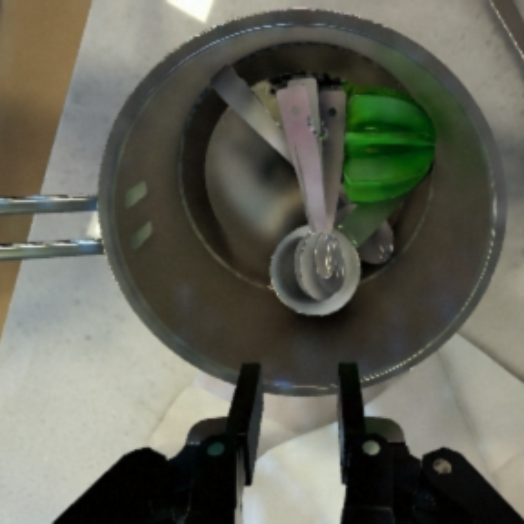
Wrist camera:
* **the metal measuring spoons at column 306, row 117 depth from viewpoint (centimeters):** 23
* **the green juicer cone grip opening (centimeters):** 5
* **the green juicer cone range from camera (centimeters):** 22
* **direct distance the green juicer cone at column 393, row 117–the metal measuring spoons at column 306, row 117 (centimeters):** 4
